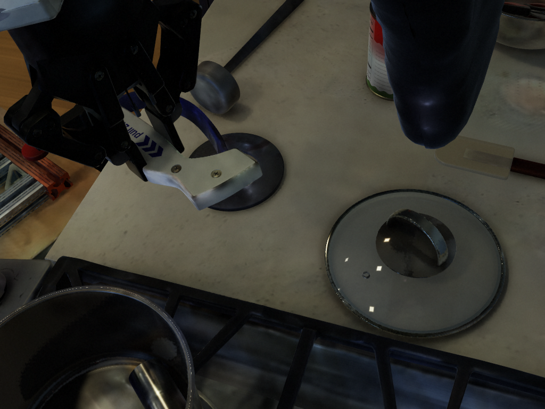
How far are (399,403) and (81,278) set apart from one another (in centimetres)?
31.9

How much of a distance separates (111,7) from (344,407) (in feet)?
1.369

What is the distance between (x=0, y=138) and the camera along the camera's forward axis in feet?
3.296

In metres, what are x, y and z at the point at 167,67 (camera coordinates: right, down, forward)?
(-0.069, -0.090, 0.426)

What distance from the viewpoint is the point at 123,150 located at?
412mm

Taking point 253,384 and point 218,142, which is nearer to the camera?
point 218,142

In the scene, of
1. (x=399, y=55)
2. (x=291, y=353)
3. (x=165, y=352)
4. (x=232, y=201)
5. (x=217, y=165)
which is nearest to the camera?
(x=399, y=55)

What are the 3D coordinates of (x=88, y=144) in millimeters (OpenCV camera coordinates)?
(-112, -36, 393)

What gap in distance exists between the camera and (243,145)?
2.503ft

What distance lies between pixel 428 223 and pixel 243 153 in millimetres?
243

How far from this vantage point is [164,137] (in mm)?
449

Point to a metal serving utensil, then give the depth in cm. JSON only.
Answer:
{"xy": [222, 89], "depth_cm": 76.2}

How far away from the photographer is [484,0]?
275 millimetres

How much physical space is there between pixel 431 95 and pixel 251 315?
345mm

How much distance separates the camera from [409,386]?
0.574m

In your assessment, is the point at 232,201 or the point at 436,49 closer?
the point at 436,49

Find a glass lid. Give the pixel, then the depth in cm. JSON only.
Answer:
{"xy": [450, 266], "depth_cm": 61.3}

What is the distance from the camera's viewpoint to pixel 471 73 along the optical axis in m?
0.296

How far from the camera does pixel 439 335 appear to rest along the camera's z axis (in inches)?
23.31

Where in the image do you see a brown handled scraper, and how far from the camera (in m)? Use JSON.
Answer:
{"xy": [456, 155], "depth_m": 0.730}
